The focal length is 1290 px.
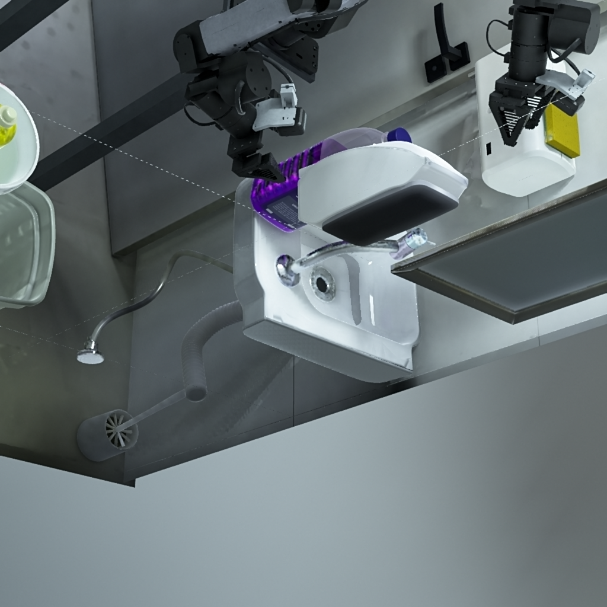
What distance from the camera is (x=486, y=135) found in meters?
2.25

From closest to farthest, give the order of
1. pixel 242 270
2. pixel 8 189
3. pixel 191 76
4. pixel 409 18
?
1. pixel 8 189
2. pixel 242 270
3. pixel 191 76
4. pixel 409 18

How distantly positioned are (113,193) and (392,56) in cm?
89.3

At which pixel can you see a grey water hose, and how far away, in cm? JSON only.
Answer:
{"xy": [89, 346], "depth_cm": 225.7}

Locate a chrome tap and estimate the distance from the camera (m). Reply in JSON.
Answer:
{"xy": [399, 246], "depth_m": 2.128}

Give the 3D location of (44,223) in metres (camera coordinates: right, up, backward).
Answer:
(-0.487, 0.150, -2.429)

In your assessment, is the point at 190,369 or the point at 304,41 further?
the point at 190,369

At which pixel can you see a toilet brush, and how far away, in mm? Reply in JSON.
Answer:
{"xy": [115, 433], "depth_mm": 2841}

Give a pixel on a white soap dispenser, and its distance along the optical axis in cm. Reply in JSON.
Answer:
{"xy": [441, 190], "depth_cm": 172.5}

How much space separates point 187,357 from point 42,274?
317 millimetres

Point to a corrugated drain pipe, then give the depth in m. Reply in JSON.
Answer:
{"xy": [194, 351], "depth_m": 2.492}

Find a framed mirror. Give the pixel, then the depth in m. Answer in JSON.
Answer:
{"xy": [555, 236], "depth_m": 1.848}

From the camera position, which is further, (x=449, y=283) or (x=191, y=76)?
(x=191, y=76)

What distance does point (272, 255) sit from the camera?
2.17m

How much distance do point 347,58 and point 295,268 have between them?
659 mm

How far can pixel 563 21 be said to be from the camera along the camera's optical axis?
6.232ft

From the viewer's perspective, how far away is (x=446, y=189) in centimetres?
174.4

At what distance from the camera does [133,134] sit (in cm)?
247.6

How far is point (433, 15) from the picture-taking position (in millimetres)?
2479

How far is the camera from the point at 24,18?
2.19m

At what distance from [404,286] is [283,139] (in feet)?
1.61

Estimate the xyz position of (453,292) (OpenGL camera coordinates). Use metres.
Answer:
(0.234, 0.017, -2.017)

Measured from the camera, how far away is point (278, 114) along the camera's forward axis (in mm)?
1966
